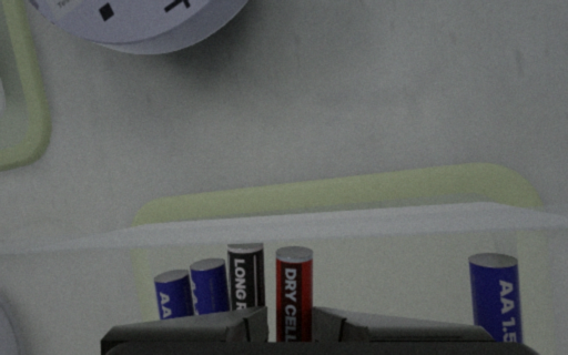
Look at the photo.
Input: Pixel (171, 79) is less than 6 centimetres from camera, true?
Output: nope
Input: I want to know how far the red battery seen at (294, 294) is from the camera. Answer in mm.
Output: around 125 millimetres
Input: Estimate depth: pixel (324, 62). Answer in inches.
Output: around 5.2 inches
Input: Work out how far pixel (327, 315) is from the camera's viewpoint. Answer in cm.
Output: around 9.1 centimetres
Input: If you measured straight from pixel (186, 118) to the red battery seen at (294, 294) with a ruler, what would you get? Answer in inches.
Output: around 3.3 inches
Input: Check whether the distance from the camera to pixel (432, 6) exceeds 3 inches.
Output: yep
